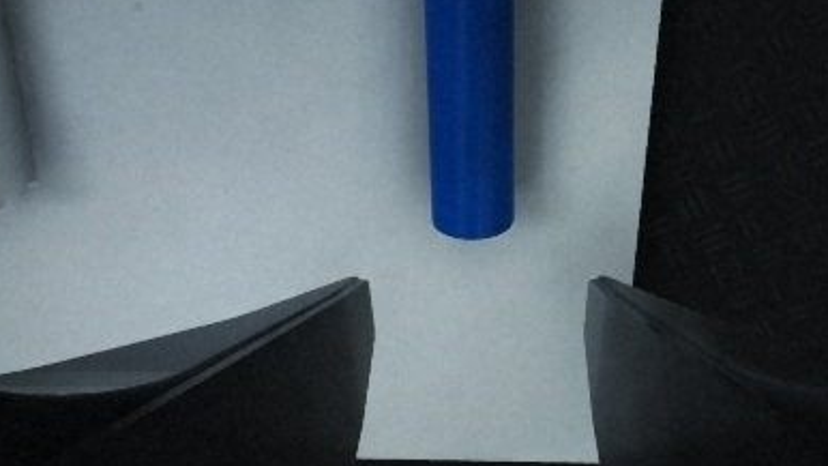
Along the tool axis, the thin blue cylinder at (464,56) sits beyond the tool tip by 3.2 centimetres.
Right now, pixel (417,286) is 4.8 centimetres from the gripper tips.
